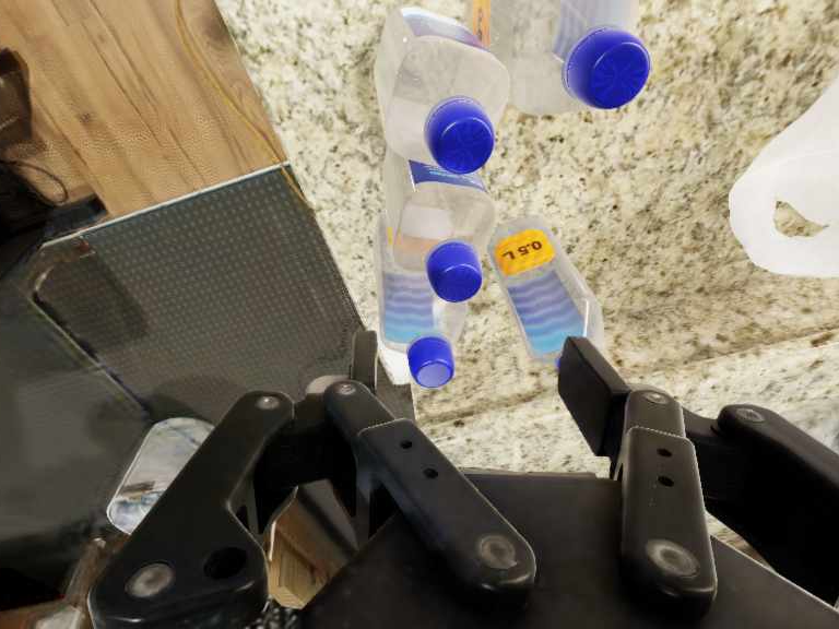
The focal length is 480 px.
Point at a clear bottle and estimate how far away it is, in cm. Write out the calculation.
Location: (550, 294)
Endpoints: (506, 306), (581, 275)
Apparent size = sqrt((581 - 506)^2 + (306 - 275)^2) = 81 px
True size: about 6.1 cm
Depth = focal length * true size / apparent size = 480 * 6.1 / 81 = 36.1 cm
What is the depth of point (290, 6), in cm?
33.0
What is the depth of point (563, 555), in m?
0.076
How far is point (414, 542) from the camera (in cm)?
7.8
